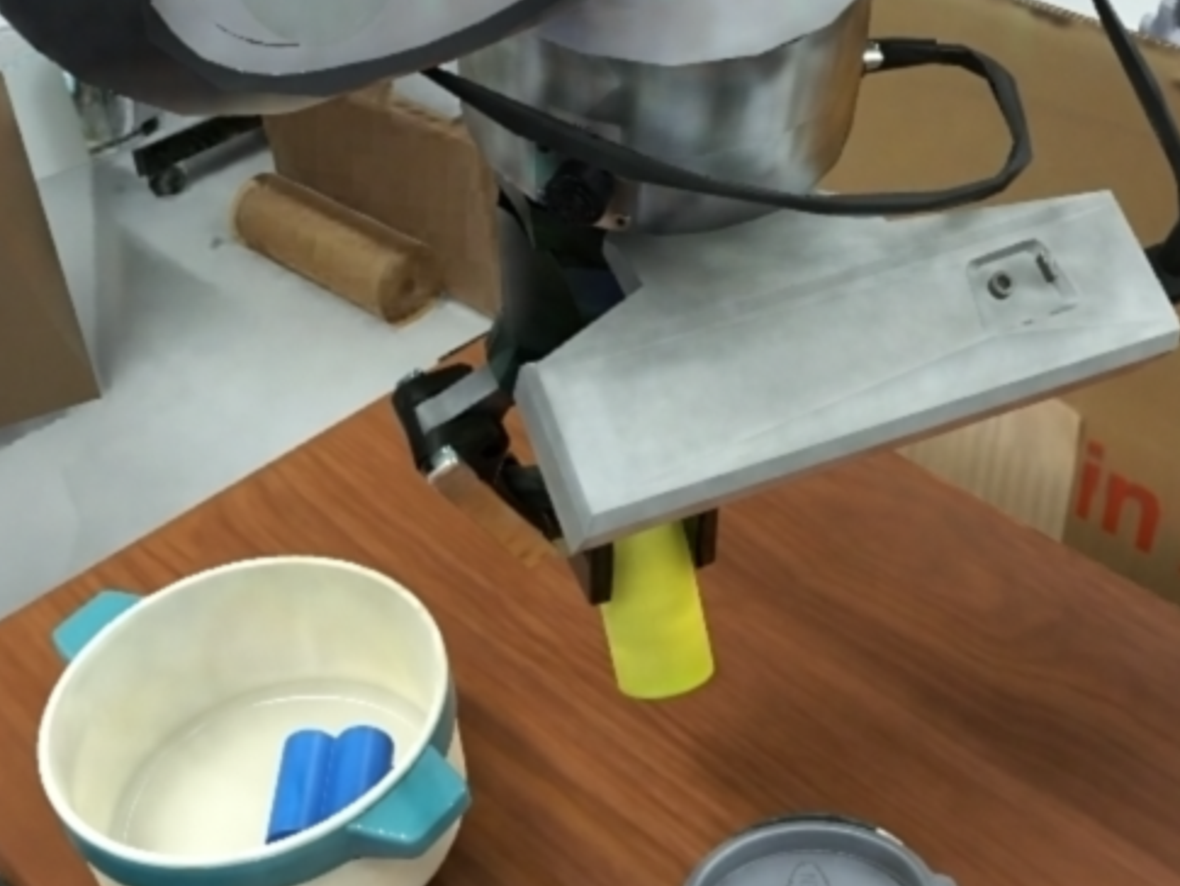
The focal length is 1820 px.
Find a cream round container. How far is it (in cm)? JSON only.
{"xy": [147, 697], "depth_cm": 60.0}
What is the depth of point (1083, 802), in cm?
55.1
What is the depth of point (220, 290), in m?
2.263
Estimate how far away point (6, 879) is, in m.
0.589
